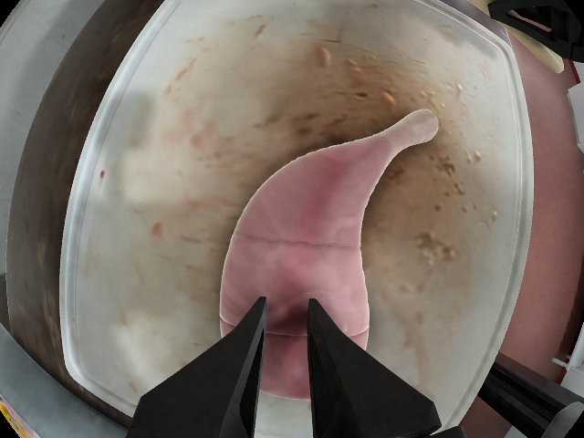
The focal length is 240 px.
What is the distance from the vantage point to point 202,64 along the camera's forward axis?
14.7 centimetres

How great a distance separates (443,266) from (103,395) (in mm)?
316

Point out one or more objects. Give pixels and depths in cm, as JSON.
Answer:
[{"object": "raw pink meat", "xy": [328, 202], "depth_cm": 11.3}]

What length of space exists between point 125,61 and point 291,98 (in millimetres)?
161

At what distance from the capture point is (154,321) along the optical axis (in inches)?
5.47

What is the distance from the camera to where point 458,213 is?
0.476ft

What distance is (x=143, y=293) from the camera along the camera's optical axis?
0.140m

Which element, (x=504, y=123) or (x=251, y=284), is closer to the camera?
(x=251, y=284)

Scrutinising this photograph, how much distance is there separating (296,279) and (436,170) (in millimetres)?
123

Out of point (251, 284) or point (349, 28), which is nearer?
point (251, 284)

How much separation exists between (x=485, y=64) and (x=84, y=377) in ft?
1.677

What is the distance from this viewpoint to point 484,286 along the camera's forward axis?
0.143 meters

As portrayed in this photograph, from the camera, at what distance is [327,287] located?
0.111 metres

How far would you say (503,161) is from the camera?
14.8 cm

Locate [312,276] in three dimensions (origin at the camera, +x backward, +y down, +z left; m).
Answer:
(-0.111, 0.027, -0.010)

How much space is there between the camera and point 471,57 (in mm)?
152

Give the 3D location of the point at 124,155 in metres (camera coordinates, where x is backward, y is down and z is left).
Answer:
(-0.143, -0.047, 0.123)
